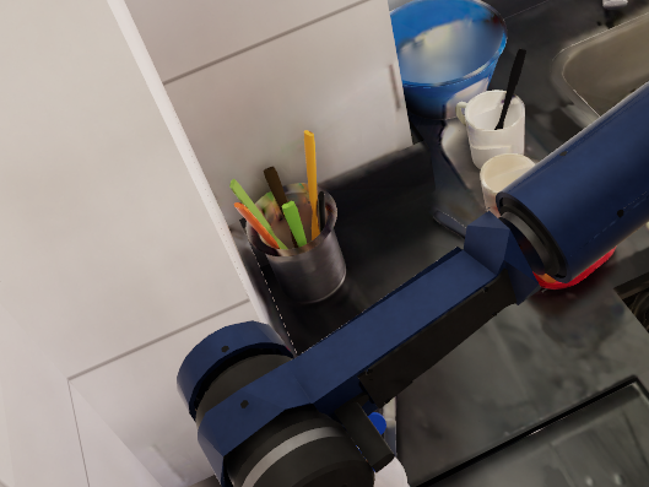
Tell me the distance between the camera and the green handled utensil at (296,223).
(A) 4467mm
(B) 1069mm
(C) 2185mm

B

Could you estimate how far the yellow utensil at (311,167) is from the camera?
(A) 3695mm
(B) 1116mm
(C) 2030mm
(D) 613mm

B

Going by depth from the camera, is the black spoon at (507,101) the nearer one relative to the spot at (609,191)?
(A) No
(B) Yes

A

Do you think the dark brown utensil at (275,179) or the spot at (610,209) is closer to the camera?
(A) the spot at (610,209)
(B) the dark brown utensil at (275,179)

A

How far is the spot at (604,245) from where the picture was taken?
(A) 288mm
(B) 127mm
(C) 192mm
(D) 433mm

D

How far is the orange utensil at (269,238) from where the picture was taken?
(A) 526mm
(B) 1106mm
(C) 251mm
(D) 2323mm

B

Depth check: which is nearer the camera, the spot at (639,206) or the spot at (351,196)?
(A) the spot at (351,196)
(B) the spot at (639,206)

B

